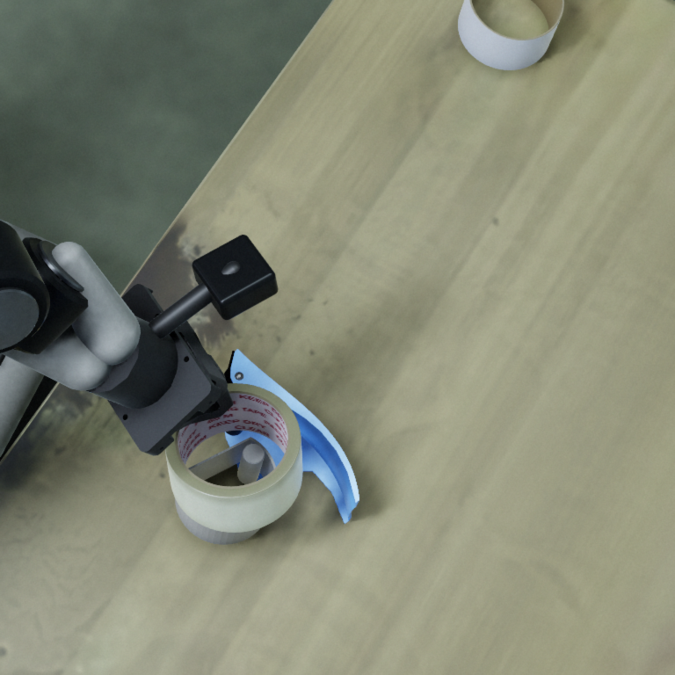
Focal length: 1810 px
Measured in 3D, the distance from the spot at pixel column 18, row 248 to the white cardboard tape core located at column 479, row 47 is 57 centimeters.
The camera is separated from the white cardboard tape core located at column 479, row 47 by 150 centimeters.
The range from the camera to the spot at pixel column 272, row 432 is 129 centimeters.
